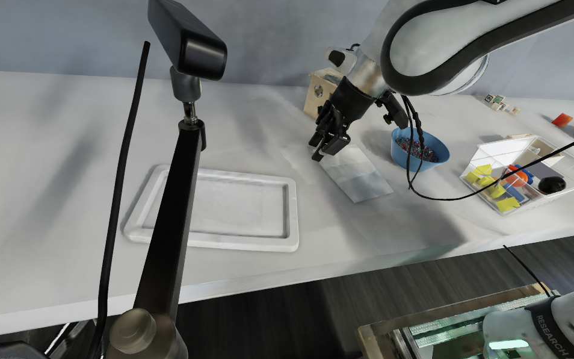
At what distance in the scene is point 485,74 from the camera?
1.197m

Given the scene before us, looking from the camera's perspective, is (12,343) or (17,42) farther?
(17,42)

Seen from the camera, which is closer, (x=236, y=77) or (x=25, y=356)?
(x=25, y=356)

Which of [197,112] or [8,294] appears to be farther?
[197,112]

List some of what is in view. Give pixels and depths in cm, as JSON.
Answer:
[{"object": "blue bowl", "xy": [443, 154], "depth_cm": 73.8}, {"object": "white paper towel", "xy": [367, 179], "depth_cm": 67.6}]

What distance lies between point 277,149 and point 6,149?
64.1 cm

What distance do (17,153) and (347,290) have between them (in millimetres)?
1598

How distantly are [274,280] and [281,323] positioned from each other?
1.037 meters

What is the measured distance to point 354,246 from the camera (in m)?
0.523

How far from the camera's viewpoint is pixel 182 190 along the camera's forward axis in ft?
0.691

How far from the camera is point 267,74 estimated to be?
3.125ft

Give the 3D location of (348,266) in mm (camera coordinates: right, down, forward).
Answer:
(134, 191, 524)

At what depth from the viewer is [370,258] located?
1.700 ft

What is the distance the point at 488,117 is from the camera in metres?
1.113

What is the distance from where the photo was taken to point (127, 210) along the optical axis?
1.615 feet

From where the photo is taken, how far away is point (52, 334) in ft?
3.745

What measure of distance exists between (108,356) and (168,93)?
0.855m

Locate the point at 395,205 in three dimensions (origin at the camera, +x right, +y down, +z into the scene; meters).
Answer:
(0.282, 0.069, 0.628)
